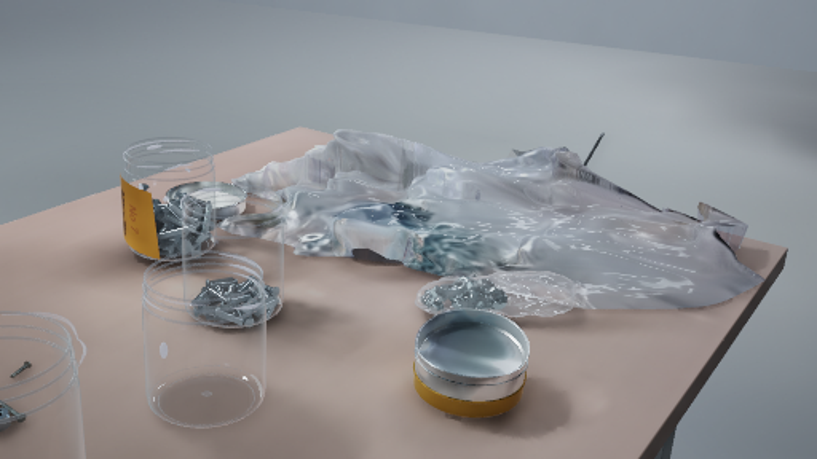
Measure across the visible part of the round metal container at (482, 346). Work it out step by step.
Actual size ~ 8.4 cm
Opposite edges: (414, 346), (529, 346)
Size in pixels = 529 - 414 = 115 px
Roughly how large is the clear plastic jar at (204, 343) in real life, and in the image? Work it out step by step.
Actual size ~ 12.3 cm
Opposite edges: (204, 250), (204, 426)
Size in pixels = 426 - 250 = 176 px
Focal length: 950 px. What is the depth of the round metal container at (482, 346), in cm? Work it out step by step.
Depth = focal length * actual size / size in pixels = 950 * 8.4 / 115 = 69.4 cm
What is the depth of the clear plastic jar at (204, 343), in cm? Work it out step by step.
Depth = focal length * actual size / size in pixels = 950 * 12.3 / 176 = 66.4 cm
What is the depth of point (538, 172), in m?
1.013
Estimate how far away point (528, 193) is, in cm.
100.7
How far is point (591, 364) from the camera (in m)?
0.751
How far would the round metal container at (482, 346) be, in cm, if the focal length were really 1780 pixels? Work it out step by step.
Depth = focal length * actual size / size in pixels = 1780 * 8.4 / 115 = 130.0 cm
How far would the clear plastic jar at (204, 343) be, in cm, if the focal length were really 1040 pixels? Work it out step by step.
Depth = focal length * actual size / size in pixels = 1040 * 12.3 / 176 = 72.7 cm
